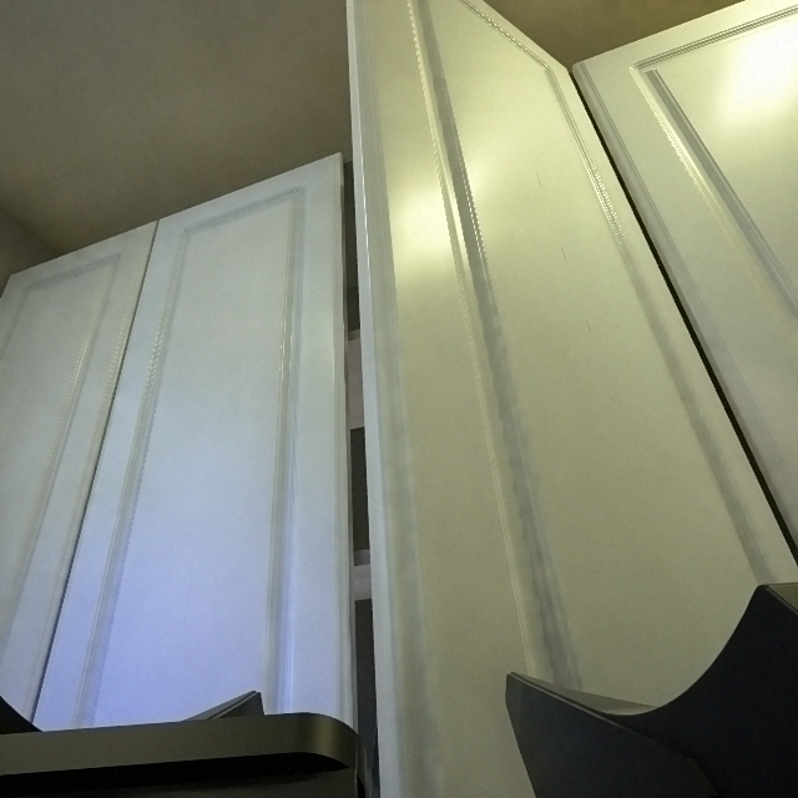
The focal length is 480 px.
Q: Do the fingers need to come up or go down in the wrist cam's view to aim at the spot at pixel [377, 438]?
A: Up
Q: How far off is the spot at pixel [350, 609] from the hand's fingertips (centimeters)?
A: ~34.8 centimetres
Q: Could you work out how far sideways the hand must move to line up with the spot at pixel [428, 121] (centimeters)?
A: 4.5 centimetres right
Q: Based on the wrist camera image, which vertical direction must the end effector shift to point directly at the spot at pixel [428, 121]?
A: Up
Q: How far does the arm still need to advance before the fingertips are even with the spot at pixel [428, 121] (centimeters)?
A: ~31.6 centimetres
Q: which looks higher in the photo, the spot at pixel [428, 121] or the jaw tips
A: The spot at pixel [428, 121]
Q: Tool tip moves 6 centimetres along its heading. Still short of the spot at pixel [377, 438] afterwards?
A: Yes
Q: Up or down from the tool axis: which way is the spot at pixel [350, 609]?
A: Down
